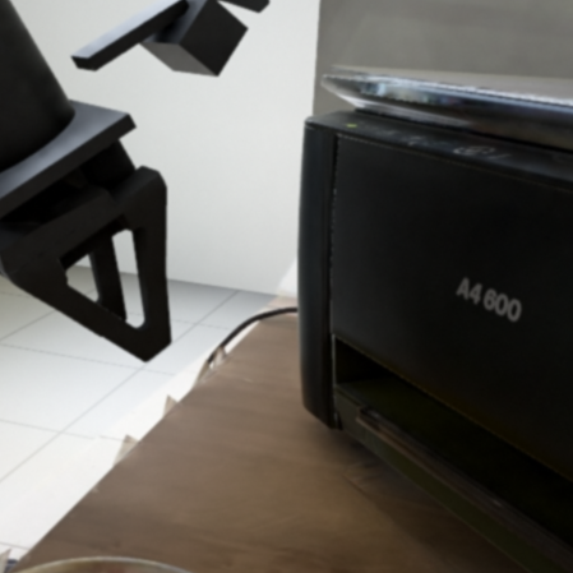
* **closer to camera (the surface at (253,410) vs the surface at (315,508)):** The surface at (315,508).
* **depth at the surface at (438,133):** 41.8 cm.
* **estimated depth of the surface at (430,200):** 38.5 cm.
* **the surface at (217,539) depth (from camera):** 40.9 cm.
